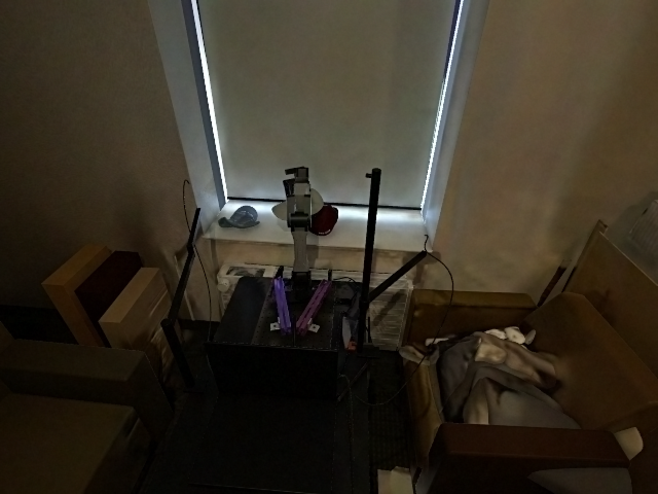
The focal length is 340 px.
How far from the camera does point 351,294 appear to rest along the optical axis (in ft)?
5.10

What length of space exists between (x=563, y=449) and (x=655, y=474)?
47.5 cm

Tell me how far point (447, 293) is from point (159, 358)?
5.267ft

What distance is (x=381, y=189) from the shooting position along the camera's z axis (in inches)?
79.36

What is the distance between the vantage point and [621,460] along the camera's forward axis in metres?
1.07

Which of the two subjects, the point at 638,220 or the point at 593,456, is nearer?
the point at 593,456

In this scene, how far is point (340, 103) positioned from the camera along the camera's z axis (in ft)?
5.79

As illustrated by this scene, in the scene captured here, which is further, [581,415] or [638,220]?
[638,220]

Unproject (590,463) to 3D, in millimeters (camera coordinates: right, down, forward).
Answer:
(828, 685, 1078)

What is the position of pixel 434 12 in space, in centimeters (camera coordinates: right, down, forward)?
(47.0, -104.3, 152.0)

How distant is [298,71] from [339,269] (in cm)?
104.2

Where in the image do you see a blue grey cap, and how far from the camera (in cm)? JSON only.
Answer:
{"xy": [241, 216], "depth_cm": 190.4}

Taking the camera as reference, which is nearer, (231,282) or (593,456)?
(593,456)

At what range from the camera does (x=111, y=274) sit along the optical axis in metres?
1.72

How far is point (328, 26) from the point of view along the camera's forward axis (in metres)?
1.58

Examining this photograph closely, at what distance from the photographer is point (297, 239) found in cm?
132.6

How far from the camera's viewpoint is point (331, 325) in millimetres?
1379

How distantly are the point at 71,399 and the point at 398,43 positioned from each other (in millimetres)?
2192
